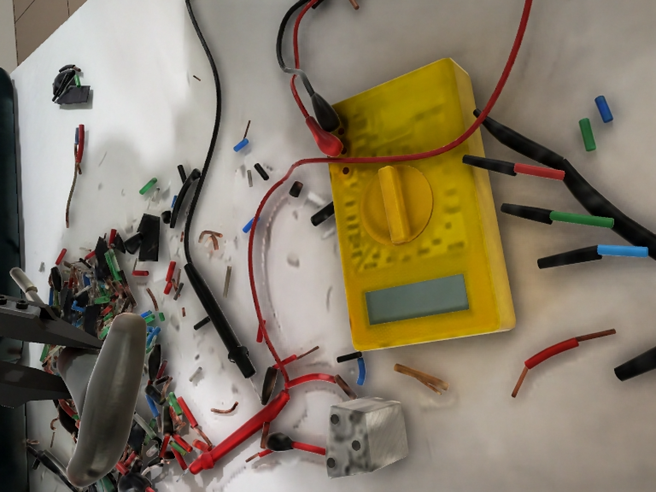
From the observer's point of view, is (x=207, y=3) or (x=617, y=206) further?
(x=207, y=3)

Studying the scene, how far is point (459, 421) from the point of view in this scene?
255 mm

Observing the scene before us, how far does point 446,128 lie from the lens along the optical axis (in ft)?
0.803

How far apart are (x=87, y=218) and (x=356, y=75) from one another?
0.930ft

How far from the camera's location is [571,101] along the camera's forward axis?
0.782ft

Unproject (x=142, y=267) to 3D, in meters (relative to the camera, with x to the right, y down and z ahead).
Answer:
(-0.142, 0.017, 0.414)

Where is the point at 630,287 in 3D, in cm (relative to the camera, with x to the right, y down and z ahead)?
(12.2, 1.7, 21.8)

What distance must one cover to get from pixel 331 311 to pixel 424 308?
7.5 centimetres

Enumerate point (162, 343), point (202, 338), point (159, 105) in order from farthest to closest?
point (159, 105) > point (162, 343) > point (202, 338)

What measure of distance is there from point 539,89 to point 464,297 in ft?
0.335

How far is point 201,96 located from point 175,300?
0.482ft

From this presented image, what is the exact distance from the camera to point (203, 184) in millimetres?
380

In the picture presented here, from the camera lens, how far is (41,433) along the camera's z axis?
1.576 feet

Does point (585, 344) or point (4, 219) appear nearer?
point (585, 344)

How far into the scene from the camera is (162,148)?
412mm

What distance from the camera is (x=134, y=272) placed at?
412 millimetres

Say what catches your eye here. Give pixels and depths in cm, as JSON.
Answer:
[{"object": "silver-grey block", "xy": [364, 444], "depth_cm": 24.5}, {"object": "black taped cable", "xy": [509, 137], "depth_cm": 22.8}]

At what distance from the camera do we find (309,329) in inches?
12.32
